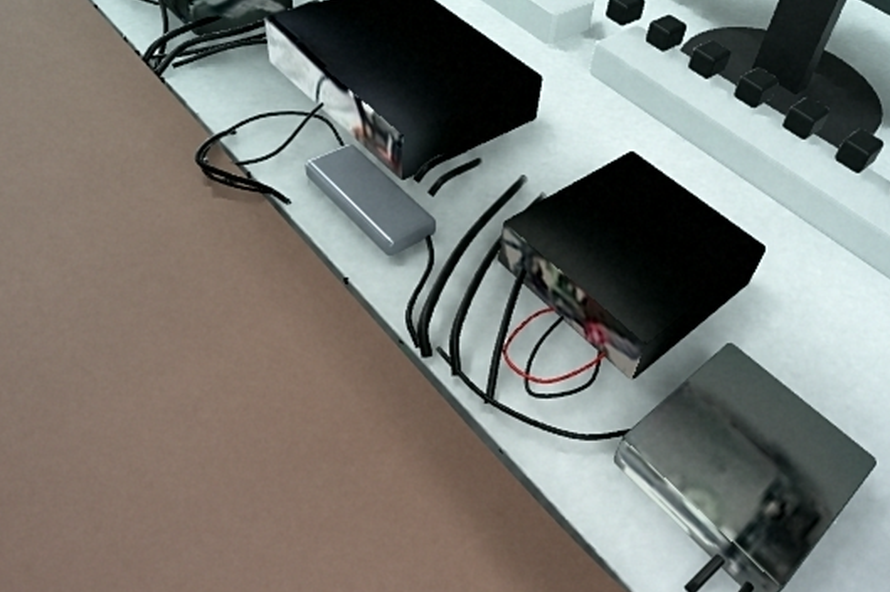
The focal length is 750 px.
What's the grasp width for the grey hub? [cm] Tell me briefly. Answer: The grey hub: about 4.1 centimetres.
